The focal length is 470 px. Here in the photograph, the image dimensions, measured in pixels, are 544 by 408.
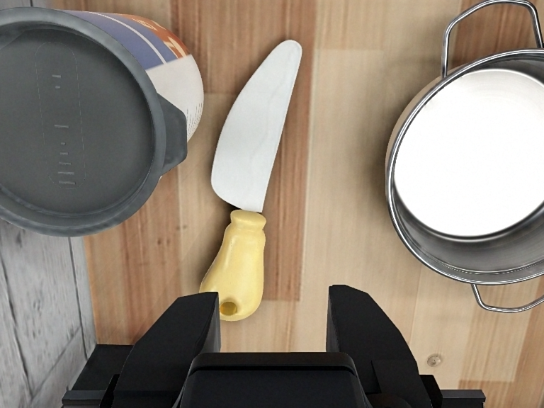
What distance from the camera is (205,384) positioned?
0.241ft

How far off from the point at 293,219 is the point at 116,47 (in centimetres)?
12.5

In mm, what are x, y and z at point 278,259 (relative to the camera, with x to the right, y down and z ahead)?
(3, 27, 233)

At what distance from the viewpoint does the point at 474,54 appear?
0.199 meters

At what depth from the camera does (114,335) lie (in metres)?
0.249

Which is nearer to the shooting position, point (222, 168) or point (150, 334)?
point (150, 334)

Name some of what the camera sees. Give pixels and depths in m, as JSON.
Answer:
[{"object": "metal vessel", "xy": [492, 181], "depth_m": 0.216}, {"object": "toy knife", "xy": [236, 258], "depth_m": 0.215}]

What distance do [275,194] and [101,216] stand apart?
95 mm

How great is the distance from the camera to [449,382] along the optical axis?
259mm

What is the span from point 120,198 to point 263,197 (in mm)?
81

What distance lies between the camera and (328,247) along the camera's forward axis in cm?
23.1

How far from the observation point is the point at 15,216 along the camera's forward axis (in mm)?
139

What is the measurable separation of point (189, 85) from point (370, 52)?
0.078 metres

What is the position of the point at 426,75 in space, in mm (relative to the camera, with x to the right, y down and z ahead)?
(66, -55, 202)

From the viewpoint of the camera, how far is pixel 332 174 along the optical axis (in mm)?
218

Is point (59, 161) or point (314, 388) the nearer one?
point (314, 388)

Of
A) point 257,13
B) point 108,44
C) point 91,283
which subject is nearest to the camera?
point 108,44

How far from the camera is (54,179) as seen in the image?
14.1 centimetres
